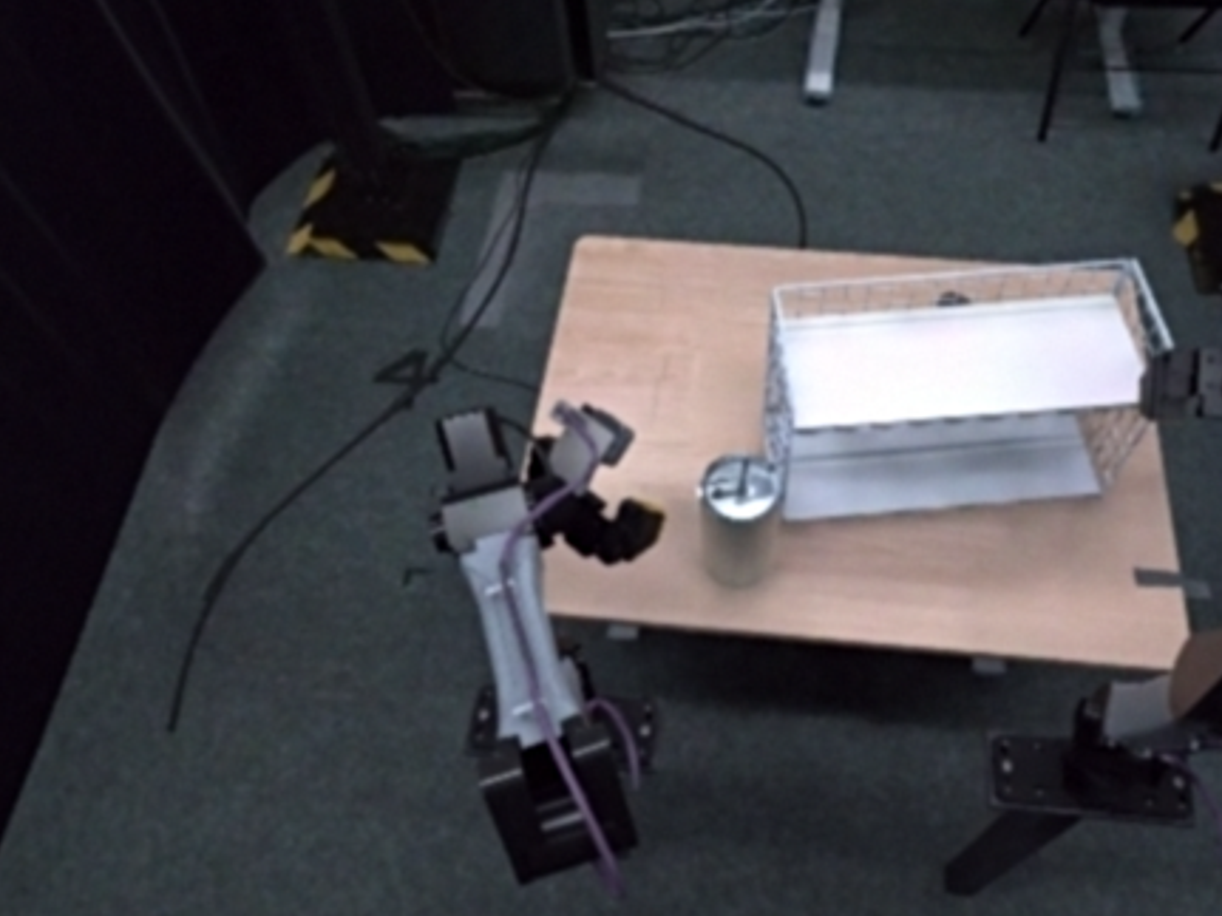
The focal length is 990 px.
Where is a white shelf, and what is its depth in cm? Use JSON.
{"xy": [1047, 333], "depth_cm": 109.3}
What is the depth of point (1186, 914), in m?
1.58
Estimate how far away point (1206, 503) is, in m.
1.97
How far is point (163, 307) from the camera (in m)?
2.04
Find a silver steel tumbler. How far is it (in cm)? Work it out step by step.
Location: (749, 554)
Endpoints: (700, 543), (773, 548)
Size in the image = sqrt((773 - 700)^2 + (548 - 543)^2) = 73 px
Actual size ≈ 8.1 cm
Distance from the camera = focal length * actual size / size in the image = 990 * 8.1 / 73 = 109.8 cm
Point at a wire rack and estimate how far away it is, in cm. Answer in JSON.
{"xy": [783, 387], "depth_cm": 107.3}
